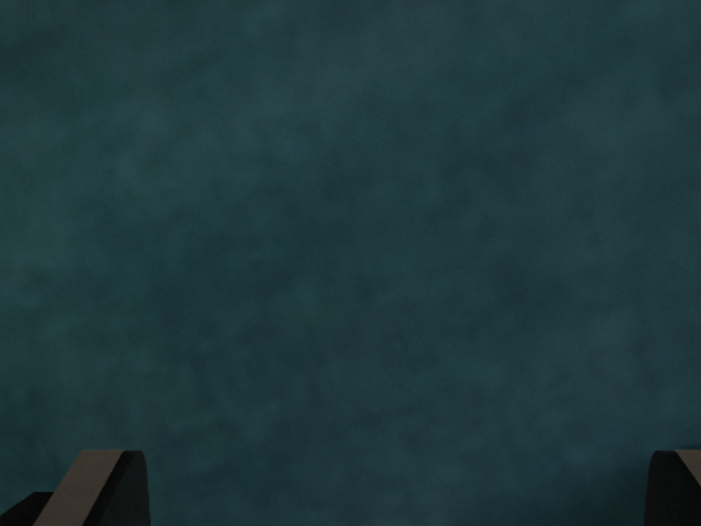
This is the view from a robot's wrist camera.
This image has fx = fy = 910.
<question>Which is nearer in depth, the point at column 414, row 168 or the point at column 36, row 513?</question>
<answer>The point at column 36, row 513.</answer>
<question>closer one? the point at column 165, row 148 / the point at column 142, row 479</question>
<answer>The point at column 142, row 479.</answer>
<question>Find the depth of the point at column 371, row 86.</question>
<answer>About 299 mm.</answer>
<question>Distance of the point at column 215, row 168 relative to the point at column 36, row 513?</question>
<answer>About 213 mm.</answer>
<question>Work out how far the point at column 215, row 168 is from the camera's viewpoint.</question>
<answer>About 307 mm.</answer>
